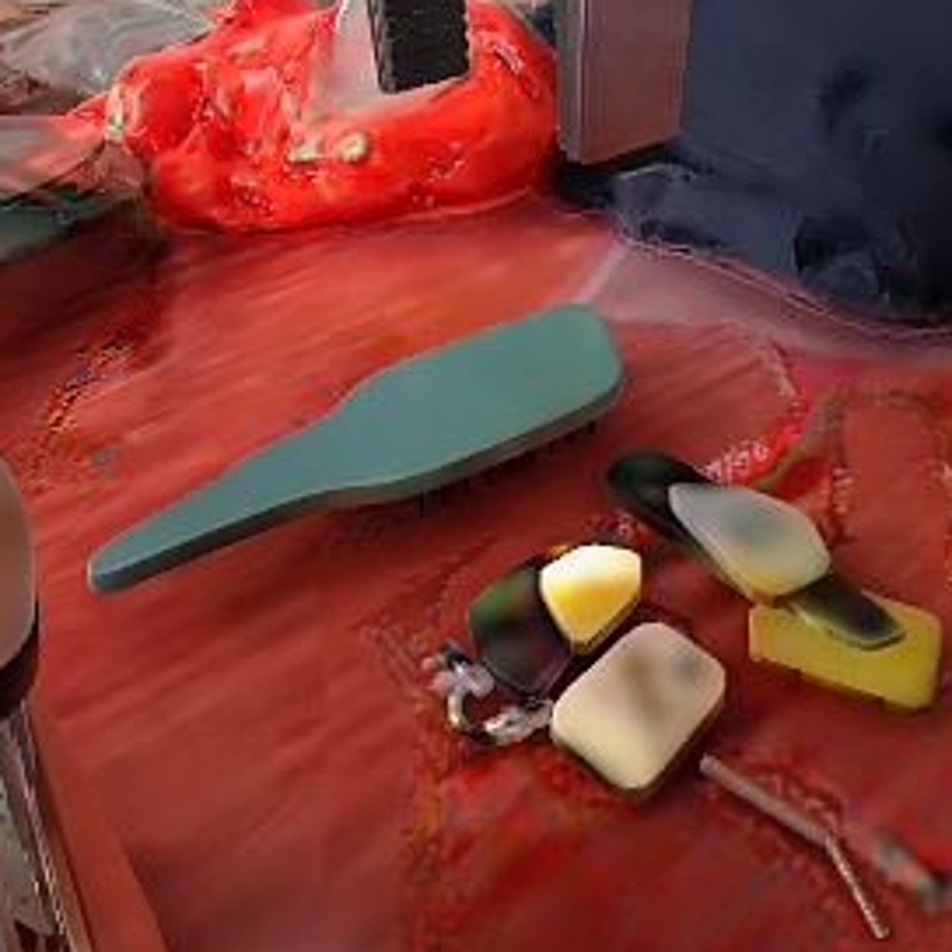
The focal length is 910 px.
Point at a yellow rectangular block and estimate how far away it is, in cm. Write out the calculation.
Location: (799, 621)
Endpoints: (616, 459), (931, 706)
Size in pixels = sqrt((931 - 616)**2 + (706 - 459)**2) = 400 px
True size ~ 7.6 cm
Distance = focal length * true size / size in pixels = 910 * 7.6 / 400 = 17.3 cm
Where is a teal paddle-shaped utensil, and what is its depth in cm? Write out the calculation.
Location: (544, 383)
Endpoints: (94, 589), (615, 342)
Size in pixels = sqrt((615 - 94)**2 + (589 - 342)**2) = 577 px
True size ~ 13.2 cm
Distance = focal length * true size / size in pixels = 910 * 13.2 / 577 = 20.8 cm
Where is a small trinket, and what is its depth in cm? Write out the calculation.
Location: (530, 610)
Endpoints: (490, 748), (664, 623)
Size in pixels = sqrt((664 - 490)**2 + (748 - 623)**2) = 214 px
True size ~ 4.0 cm
Distance = focal length * true size / size in pixels = 910 * 4.0 / 214 = 17.0 cm
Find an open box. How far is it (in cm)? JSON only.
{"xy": [78, 883], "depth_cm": 7.5}
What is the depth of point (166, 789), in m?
0.16
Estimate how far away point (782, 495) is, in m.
0.20
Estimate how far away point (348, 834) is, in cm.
14.7
